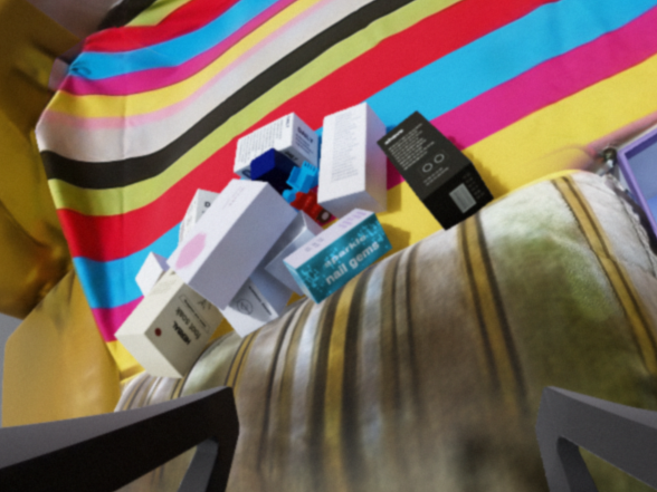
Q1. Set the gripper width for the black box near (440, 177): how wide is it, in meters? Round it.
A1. 0.04 m

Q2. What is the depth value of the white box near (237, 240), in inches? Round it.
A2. 11 in

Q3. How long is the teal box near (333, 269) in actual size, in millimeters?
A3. 70 mm

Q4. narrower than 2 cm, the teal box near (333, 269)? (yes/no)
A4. No

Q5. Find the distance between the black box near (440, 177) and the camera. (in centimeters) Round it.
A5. 25 cm

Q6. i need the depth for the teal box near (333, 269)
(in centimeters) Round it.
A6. 28 cm

